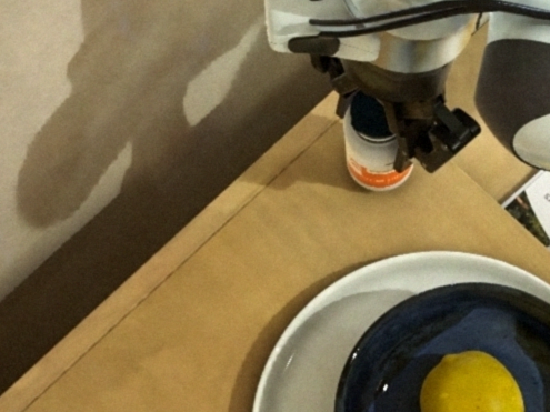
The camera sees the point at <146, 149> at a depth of one hundred forty-one centimetres.
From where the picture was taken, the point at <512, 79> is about ninety-three centimetres away.
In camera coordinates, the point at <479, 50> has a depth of one hundred thirty-eight centimetres.
